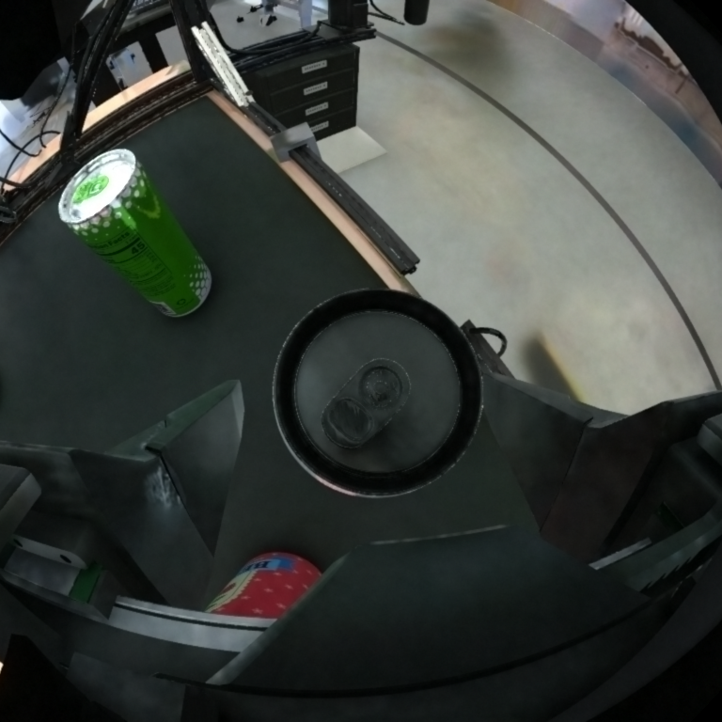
How far would the fingers have to move in a straight line to touch the green can at pixel (139, 254)?

about 6.0in

Is moving up or moving down in the wrist cam view what aims the gripper at the spot at pixel (210, 227)?

up

is the spot at pixel (82, 366) on the gripper's right side
True or false?

false

